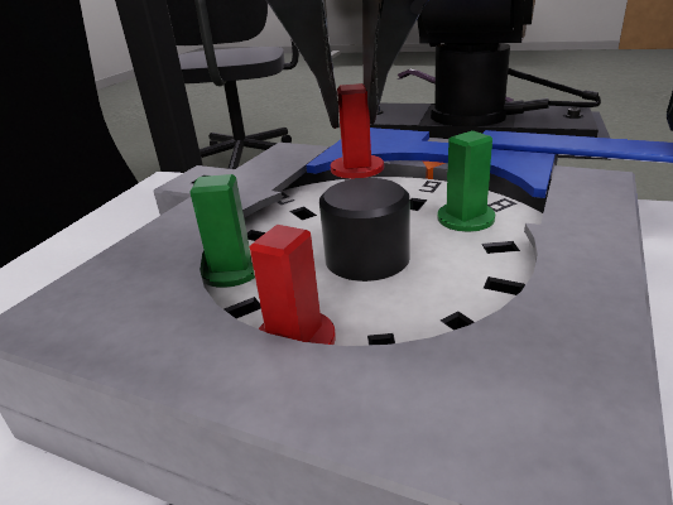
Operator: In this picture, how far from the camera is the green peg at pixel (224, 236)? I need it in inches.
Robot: 7.4
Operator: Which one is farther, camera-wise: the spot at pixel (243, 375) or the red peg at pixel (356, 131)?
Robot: red peg at pixel (356, 131)
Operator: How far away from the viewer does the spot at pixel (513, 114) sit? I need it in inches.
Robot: 17.0
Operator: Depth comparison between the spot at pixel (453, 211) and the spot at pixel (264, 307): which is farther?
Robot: spot at pixel (453, 211)
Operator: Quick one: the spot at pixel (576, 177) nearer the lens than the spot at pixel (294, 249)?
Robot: No.
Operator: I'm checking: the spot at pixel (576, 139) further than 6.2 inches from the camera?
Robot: Yes.
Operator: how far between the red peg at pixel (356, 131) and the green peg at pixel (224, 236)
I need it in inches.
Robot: 3.1
